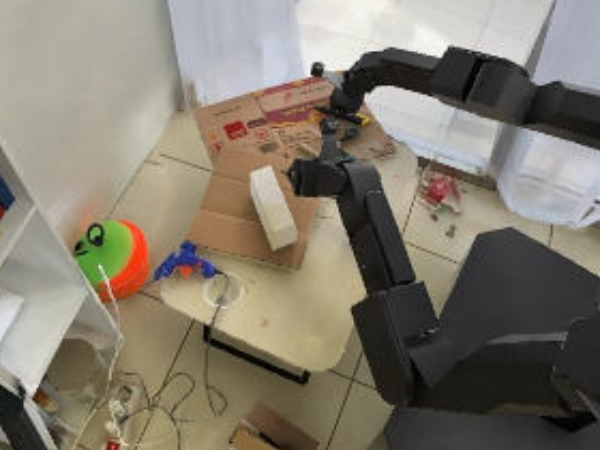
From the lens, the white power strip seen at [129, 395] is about 119.1cm away.
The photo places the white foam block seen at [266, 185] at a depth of 115.6cm.
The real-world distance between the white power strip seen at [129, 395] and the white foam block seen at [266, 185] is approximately 55.1cm.
